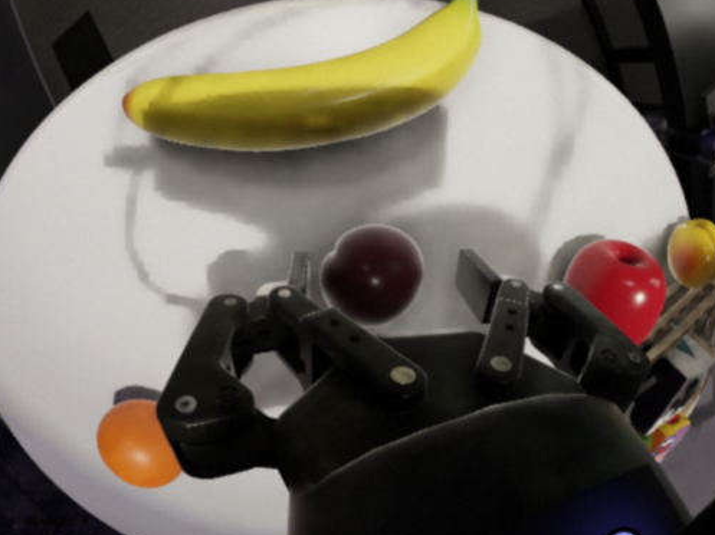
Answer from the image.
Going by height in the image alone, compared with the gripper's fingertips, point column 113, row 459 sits lower.
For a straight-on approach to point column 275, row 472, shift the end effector 7.3cm left and 22.5cm down.
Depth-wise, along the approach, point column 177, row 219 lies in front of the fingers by 1.3cm.
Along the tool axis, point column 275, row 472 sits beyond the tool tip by 1.3cm.
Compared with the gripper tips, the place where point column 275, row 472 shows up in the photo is lower.
